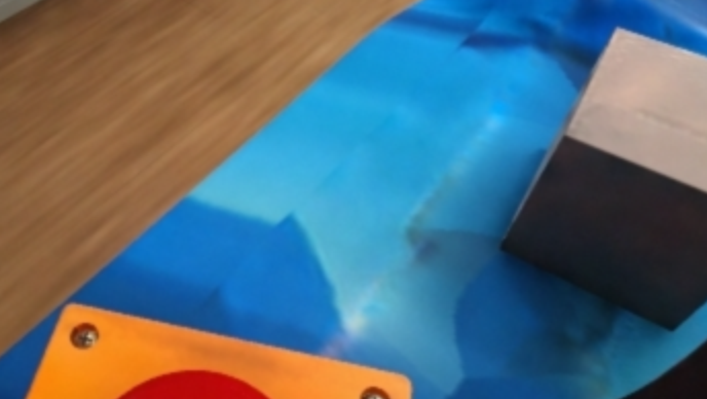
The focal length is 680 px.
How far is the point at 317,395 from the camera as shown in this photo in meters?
0.143

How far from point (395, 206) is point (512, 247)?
0.042 m

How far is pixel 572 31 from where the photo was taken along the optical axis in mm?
330

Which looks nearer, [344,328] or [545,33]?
[344,328]

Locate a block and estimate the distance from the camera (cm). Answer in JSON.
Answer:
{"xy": [681, 130], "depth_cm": 21.6}

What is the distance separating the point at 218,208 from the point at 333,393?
0.119 metres

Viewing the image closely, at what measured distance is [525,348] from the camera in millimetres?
233

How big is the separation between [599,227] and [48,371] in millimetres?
168

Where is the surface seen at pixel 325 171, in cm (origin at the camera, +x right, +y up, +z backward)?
(-1.2, 1.1, -26.4)

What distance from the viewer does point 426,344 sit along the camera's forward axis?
227mm

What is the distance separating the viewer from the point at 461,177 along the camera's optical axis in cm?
27.4

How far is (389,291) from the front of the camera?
23.7 centimetres

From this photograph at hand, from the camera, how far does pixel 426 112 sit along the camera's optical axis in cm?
29.3

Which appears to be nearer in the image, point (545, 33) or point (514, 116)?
point (514, 116)

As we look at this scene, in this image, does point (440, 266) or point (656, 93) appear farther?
point (440, 266)

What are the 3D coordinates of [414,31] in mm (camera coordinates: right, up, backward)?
(26, 78, -326)

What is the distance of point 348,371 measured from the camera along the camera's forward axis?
147mm

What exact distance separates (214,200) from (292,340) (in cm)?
6.2
